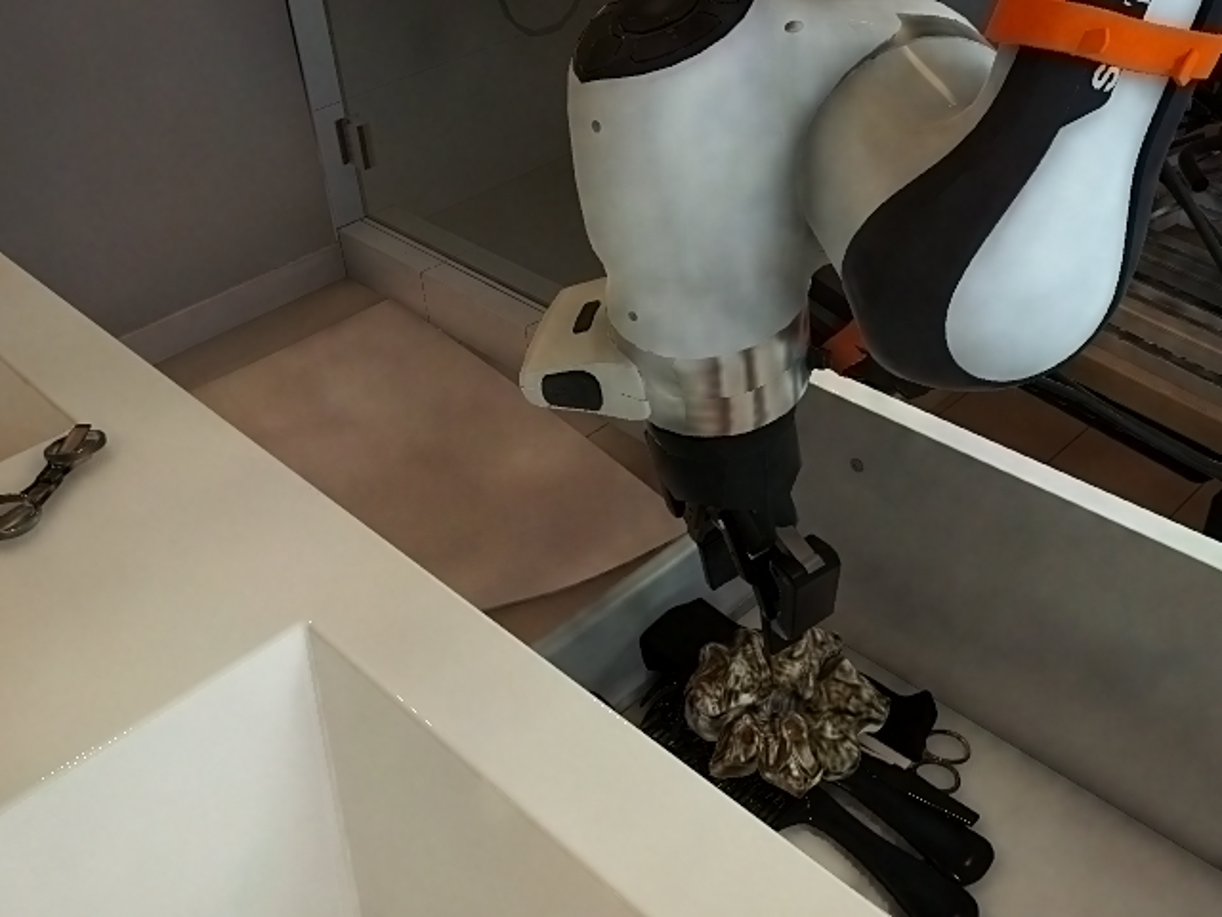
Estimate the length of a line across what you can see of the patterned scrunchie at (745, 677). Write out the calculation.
Real span ≈ 9.5 cm
Opposite edges: (707, 741), (859, 673)
Span in the image = √((859 − 707)² + (741 − 673)²) = 167 px
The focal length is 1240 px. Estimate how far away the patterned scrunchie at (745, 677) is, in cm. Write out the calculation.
Distance from the camera = focal length × real span ÷ span in the image = 1240 × 9.5 ÷ 167 = 70.5 cm
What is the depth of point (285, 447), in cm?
208.5
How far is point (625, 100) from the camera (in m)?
0.441
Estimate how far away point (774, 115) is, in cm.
45.6
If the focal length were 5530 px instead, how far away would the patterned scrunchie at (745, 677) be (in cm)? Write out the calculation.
Distance from the camera = focal length × real span ÷ span in the image = 5530 × 9.5 ÷ 167 = 314.6 cm
